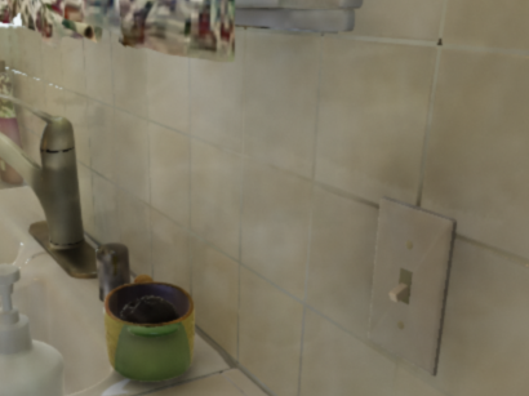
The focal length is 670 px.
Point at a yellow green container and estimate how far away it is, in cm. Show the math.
Pixel: (136, 351)
Edges: (104, 328), (194, 328)
Size in the image = 194 - 104 = 90 px
Real size ≈ 9.2 cm
Distance from the camera = focal length × real size / size in the image = 670 × 9.2 / 90 = 68.5 cm
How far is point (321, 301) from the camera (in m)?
0.56
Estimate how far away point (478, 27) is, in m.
0.38
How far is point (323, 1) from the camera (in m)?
0.46
